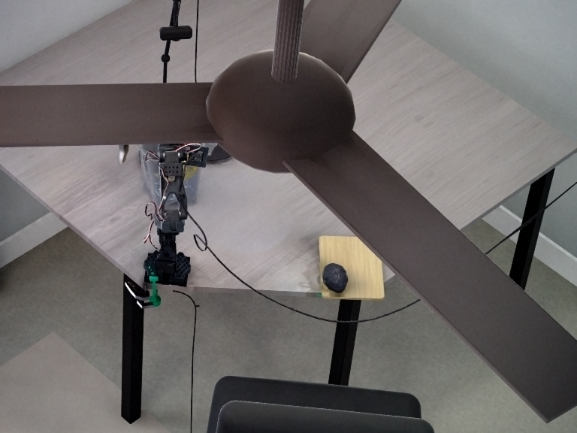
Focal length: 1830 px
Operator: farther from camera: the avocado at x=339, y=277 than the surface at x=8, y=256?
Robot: no
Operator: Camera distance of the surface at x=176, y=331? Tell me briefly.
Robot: Relative to the camera, the surface at x=176, y=331 sits at a depth of 17.1 feet.
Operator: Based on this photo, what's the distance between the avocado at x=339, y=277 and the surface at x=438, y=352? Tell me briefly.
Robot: A string stretched from the avocado at x=339, y=277 to the surface at x=438, y=352 would measure 3.3 feet.
